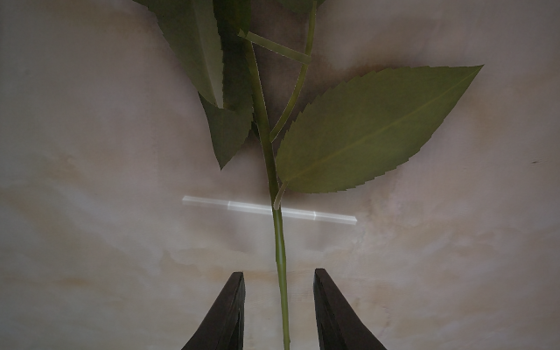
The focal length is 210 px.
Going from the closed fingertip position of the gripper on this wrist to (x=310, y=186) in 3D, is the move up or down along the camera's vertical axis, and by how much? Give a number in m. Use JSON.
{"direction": "up", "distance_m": 0.045}

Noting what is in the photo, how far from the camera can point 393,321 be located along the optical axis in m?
0.139

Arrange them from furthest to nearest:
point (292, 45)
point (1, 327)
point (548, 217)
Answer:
point (1, 327) → point (548, 217) → point (292, 45)

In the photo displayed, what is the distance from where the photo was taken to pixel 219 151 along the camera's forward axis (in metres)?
0.082

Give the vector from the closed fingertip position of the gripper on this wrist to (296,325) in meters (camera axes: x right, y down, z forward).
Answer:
(0.011, 0.049, 0.042)

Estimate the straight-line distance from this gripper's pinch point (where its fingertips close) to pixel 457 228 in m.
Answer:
0.089

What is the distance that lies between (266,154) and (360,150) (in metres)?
0.033

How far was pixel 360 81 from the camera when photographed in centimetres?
5.8

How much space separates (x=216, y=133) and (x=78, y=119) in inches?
1.95

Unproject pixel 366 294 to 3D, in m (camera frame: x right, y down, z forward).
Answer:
(0.051, 0.070, 0.126)

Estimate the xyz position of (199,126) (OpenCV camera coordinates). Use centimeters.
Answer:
(-2.9, -1.8, 7.9)

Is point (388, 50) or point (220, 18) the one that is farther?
point (388, 50)

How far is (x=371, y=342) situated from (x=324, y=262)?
0.055 m

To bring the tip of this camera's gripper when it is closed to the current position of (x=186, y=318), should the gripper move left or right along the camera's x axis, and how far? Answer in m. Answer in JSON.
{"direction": "left", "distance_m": 0.058}

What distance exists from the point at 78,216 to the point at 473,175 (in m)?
0.174

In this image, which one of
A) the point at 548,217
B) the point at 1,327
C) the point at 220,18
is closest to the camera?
the point at 220,18

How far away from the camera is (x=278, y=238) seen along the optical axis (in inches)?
3.95

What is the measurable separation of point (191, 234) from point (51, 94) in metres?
0.073

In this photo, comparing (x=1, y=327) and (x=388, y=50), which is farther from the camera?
(x=1, y=327)

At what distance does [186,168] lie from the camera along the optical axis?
0.284 feet

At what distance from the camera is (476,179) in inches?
3.57

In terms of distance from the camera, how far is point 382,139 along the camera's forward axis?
0.065 m

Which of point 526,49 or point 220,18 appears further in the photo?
point 526,49

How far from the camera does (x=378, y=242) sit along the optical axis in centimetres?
10.7

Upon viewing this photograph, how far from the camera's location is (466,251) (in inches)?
4.35

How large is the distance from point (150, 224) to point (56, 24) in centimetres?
7.7

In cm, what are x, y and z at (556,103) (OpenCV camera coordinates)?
(9.9, -2.6, 7.7)
